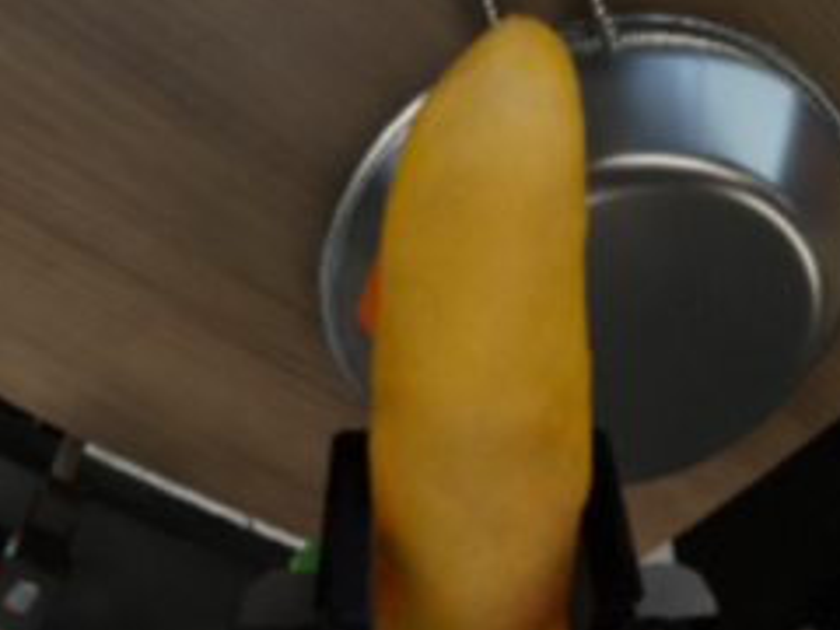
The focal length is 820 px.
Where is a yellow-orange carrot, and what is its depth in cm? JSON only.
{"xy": [505, 138], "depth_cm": 8.7}
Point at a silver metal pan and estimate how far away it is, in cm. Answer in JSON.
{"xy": [761, 250], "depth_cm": 15.6}
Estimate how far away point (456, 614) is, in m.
0.112
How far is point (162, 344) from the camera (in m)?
0.197
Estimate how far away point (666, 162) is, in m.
0.145
